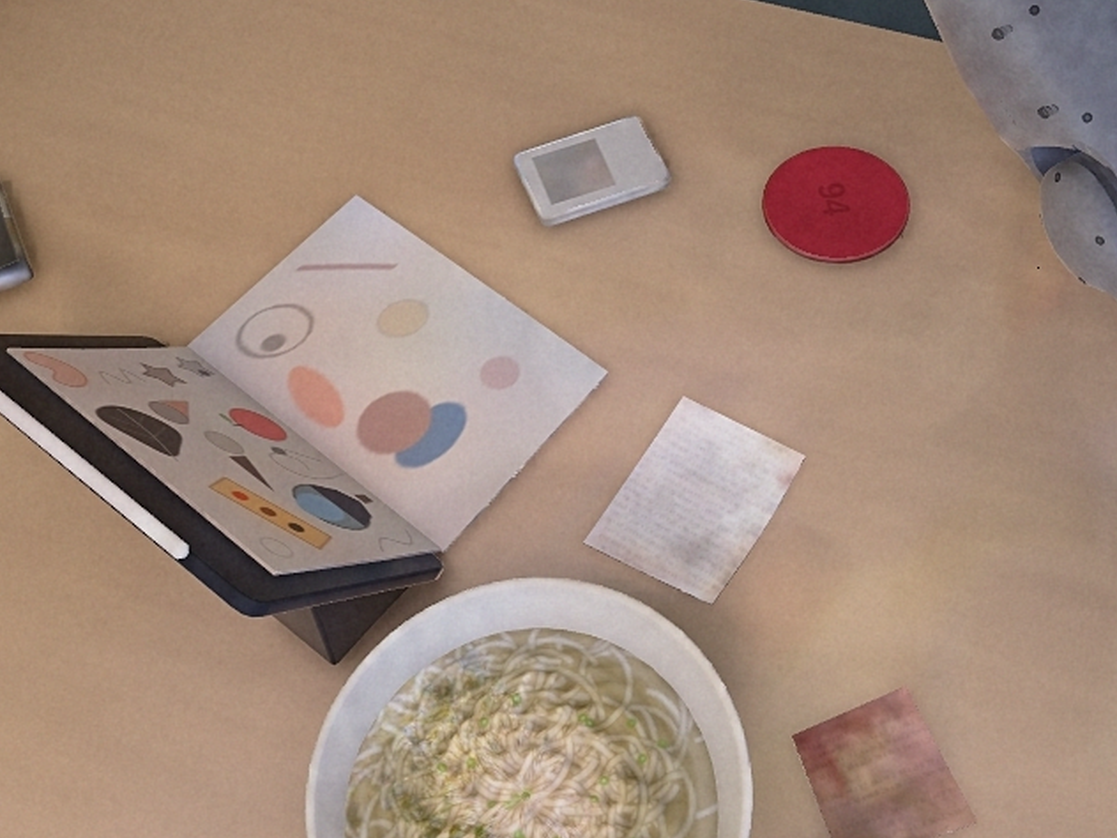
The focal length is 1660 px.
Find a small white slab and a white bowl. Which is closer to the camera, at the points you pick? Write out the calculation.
Small white slab: at (550, 177), depth: about 107.6 cm
White bowl: at (601, 821), depth: about 76.4 cm
Compare the depths: 76.4 < 107.6
Answer: white bowl
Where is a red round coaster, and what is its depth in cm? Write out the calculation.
Pixel: (845, 213)
Edge pixels: (762, 205), (910, 205)
Span in pixels = 910 - 762 = 148 px
Physical span: about 9.2 cm
Distance = focal length * physical span / span in pixels = 1660 * 9.2 / 148 = 103.2 cm
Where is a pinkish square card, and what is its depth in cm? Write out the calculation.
Pixel: (907, 799)
Edge pixels: (818, 807), (941, 754)
Span in pixels = sqrt((941 - 818)^2 + (807 - 754)^2) = 134 px
Physical span: about 6.9 cm
Distance = focal length * physical span / span in pixels = 1660 * 6.9 / 134 = 85.5 cm
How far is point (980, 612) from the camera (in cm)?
88.9
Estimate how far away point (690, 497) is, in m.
0.943
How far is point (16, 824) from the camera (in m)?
0.869
